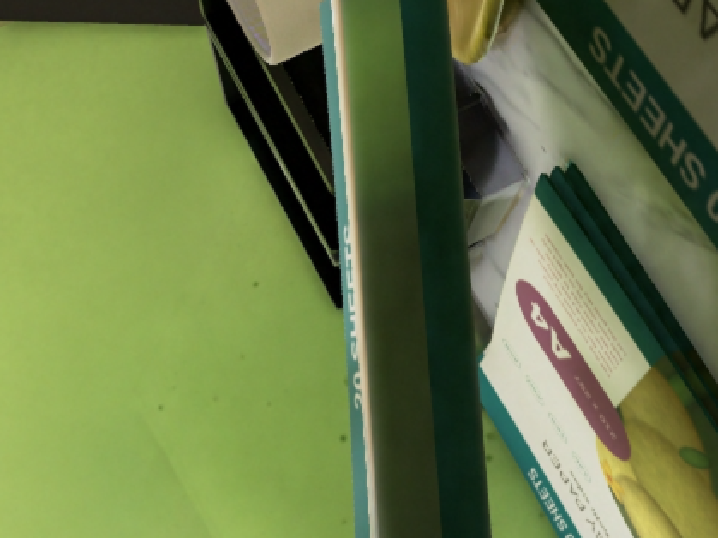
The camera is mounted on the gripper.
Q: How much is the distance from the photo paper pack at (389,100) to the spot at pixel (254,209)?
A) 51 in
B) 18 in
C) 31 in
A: C) 31 in
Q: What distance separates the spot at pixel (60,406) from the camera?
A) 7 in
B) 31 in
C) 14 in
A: B) 31 in
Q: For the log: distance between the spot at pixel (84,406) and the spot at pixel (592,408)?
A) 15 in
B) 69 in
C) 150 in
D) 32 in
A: A) 15 in
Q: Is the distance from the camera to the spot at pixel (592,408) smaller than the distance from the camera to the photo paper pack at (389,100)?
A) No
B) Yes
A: A) No
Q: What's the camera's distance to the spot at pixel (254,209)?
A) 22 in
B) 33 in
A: B) 33 in
